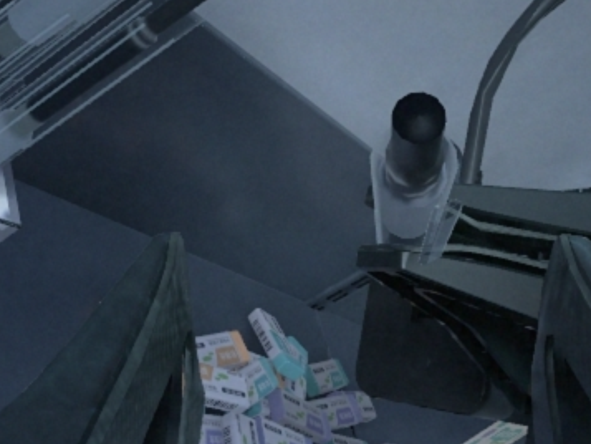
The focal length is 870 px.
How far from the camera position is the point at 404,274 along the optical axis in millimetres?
151

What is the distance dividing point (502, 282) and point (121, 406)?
8.6 cm

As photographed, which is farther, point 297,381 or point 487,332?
point 297,381

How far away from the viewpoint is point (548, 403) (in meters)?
0.103

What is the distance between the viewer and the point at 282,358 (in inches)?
22.93

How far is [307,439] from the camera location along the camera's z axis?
21.91 inches

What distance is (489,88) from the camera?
0.266m

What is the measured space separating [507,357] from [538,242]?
0.041m

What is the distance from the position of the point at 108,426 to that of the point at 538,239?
0.310 feet

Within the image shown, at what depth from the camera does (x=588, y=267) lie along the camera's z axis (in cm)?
10.0

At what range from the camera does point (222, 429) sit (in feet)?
1.645

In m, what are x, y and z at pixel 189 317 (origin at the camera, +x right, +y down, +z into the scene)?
(-0.013, 0.011, 0.106)

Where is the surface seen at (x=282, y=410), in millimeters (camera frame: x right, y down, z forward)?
(-8, 117, 553)

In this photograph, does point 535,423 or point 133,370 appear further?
point 535,423

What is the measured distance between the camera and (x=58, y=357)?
83mm

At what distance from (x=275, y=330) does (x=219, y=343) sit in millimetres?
81

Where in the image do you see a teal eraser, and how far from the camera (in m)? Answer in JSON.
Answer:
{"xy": [325, 376], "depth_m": 0.650}

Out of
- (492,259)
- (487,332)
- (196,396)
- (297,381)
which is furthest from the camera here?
(297,381)
